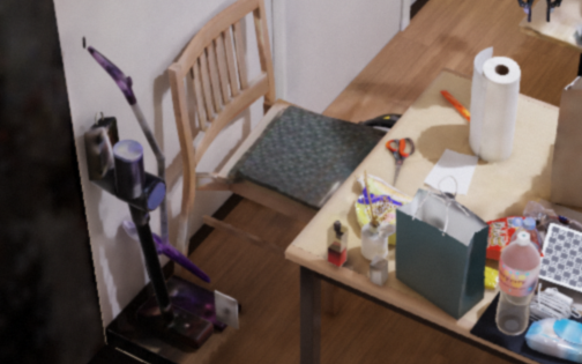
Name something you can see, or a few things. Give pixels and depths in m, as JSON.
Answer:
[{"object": "paper towel roll", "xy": [484, 136], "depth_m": 3.995}, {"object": "wooden chair", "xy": [291, 207], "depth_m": 4.437}, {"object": "paper bag", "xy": [581, 134], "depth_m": 3.763}, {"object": "white napkin", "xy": [464, 168], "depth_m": 4.023}, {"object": "black cloth", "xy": [513, 342], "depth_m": 3.545}]

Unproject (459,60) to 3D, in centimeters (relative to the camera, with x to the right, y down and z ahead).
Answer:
(65.3, -47.1, 562.2)

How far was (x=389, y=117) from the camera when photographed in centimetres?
501.5

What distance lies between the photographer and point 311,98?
17.261 ft

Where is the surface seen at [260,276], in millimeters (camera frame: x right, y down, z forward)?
(-101, 313, 4780)

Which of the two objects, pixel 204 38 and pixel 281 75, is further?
pixel 281 75

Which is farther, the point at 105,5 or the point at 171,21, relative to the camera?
the point at 171,21

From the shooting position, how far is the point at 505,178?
3992mm

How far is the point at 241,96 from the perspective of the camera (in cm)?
462.6

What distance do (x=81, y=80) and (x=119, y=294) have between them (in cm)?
87.8

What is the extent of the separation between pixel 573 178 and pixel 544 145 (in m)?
0.267

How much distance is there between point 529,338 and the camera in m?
3.510

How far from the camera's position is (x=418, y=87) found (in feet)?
18.059

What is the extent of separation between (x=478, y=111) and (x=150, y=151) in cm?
103.6

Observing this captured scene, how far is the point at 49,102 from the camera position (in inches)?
150.69

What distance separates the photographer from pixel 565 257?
3.707 m

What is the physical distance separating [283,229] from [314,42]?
687 mm

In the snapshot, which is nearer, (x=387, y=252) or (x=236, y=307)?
(x=387, y=252)
